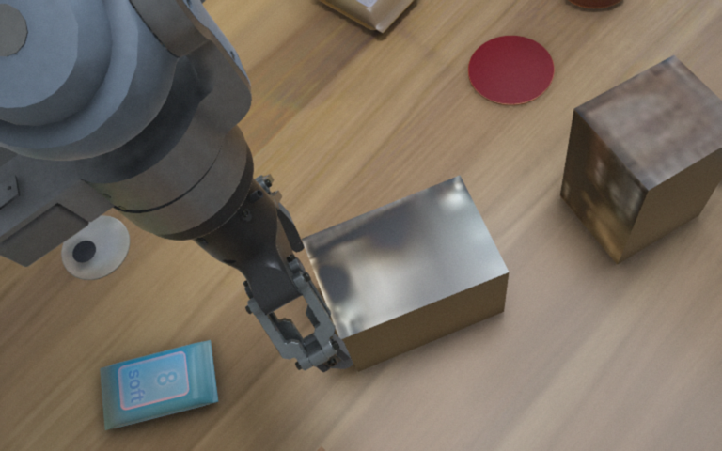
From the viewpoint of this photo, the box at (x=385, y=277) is 63.3 cm away.
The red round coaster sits 81.9 cm from the camera.
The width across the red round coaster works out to 8.7 cm.
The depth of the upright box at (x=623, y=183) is 61.5 cm.
